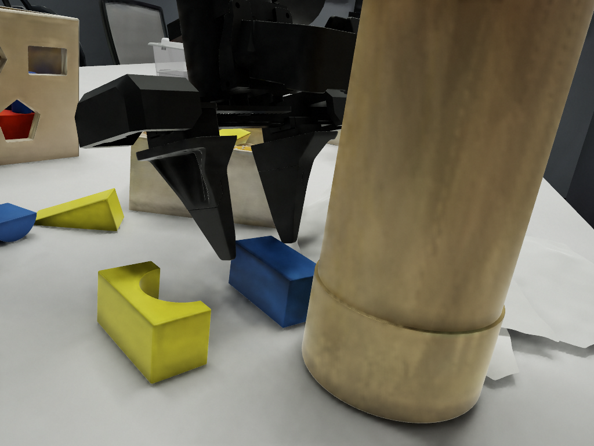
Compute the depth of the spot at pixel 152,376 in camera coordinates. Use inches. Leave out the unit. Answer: 9.1
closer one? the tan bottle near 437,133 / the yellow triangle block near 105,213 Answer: tan bottle
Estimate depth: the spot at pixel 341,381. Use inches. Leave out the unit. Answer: 9.3
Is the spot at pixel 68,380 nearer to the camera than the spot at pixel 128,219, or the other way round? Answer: spot at pixel 68,380
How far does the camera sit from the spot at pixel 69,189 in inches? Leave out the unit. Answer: 18.3
